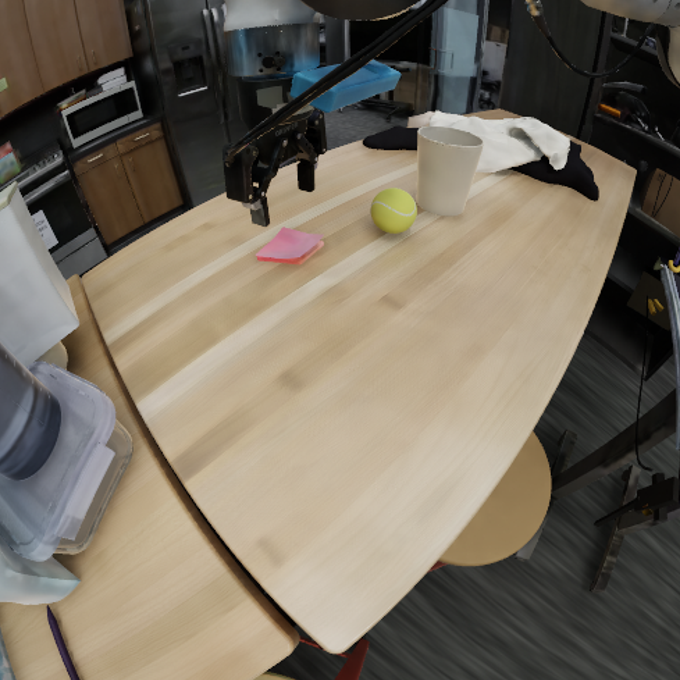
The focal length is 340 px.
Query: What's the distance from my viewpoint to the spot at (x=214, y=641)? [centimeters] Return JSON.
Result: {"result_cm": 17.2}
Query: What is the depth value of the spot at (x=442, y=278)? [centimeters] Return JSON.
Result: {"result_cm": 39.9}
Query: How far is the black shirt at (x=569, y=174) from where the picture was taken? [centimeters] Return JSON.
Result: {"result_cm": 57.7}
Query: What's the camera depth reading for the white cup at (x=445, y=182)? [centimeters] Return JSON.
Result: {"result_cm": 44.1}
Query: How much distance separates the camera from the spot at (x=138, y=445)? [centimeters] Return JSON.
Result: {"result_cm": 27.3}
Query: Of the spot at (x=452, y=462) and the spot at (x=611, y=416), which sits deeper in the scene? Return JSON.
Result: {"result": "spot at (x=611, y=416)"}
